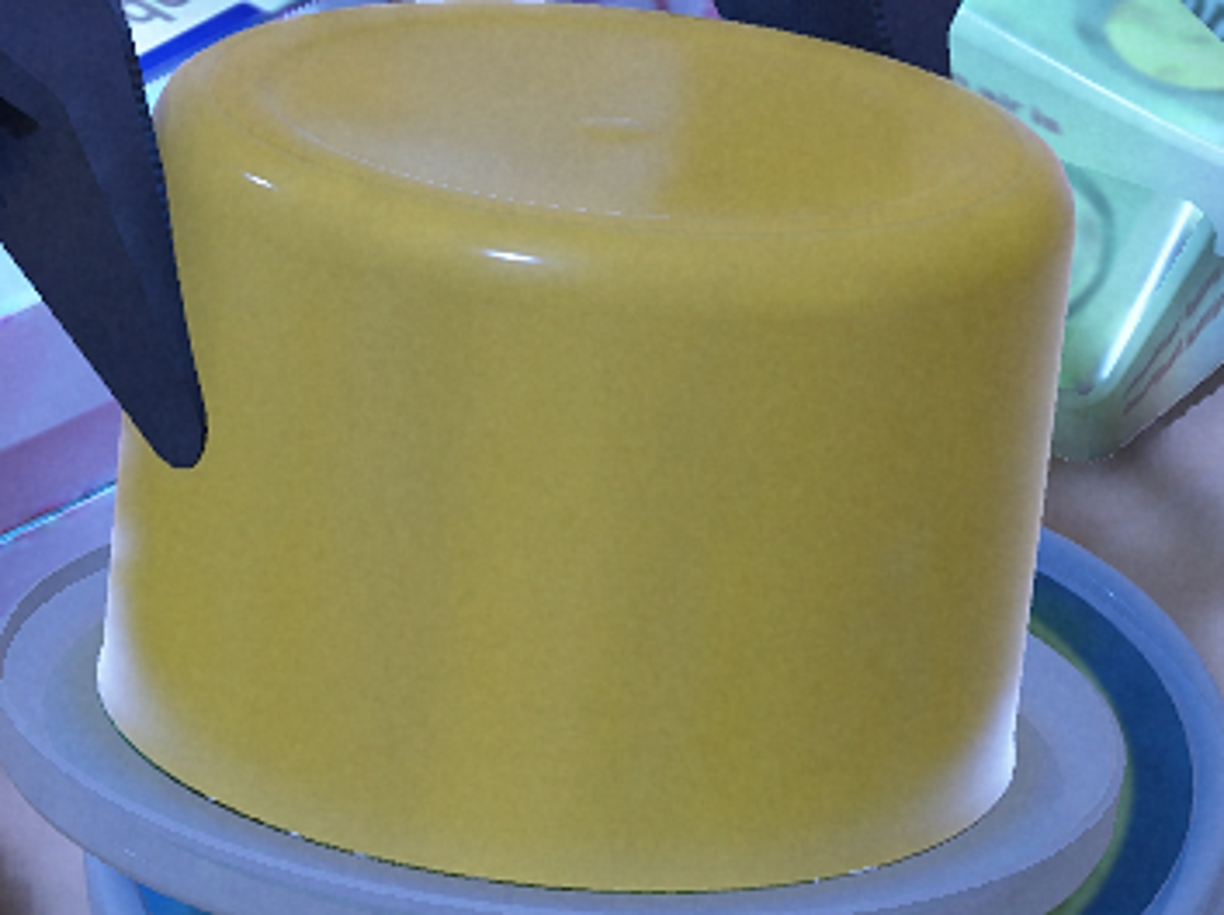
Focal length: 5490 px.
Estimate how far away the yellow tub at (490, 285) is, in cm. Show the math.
Actual span ≈ 6.9 cm
Opposite edges: (204, 409), (1043, 495)
Apparent span = √((1043 - 204)² + (495 - 409)²) = 843 px
Distance from the camera = focal length · actual span / apparent span = 5490 · 6.9 / 843 = 44.9 cm
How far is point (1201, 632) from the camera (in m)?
0.655
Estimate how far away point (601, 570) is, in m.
0.428
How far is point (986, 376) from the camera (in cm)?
43.8
